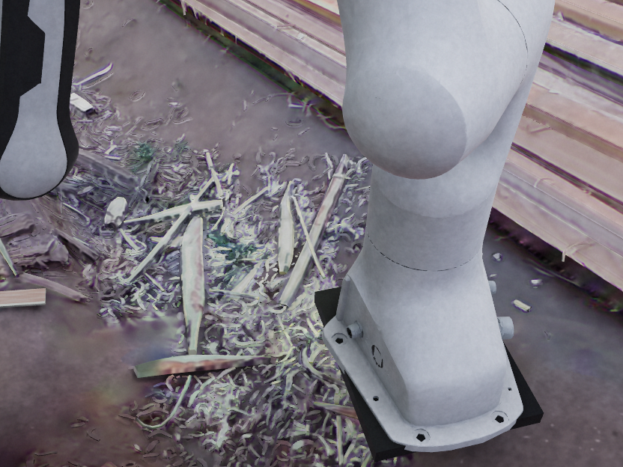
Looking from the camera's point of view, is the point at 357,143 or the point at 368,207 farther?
the point at 368,207

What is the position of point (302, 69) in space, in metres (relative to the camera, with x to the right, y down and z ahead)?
(-0.014, -0.243, 1.191)

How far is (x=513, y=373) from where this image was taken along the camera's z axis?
2.673 feet

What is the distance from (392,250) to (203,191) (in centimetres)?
57.3

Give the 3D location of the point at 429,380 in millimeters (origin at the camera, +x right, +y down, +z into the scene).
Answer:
(107, 133, 735)

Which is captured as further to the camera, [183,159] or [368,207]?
[183,159]

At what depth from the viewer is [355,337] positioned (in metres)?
0.805

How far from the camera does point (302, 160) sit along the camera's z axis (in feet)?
3.956

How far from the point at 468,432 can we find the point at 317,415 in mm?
219

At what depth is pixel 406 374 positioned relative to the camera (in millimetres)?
740

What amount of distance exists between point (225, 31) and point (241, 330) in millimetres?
558

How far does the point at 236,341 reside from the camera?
3.328 ft

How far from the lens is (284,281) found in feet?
3.553

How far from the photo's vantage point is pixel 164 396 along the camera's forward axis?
0.922 metres

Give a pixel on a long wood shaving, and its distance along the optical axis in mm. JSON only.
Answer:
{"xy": [341, 436], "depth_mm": 911}

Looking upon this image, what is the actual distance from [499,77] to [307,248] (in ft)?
1.860

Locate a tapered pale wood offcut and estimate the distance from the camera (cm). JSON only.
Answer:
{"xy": [287, 229], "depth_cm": 113.2}

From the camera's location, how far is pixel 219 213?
47.72 inches

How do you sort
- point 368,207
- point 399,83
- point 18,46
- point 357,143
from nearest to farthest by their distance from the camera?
point 399,83, point 357,143, point 18,46, point 368,207
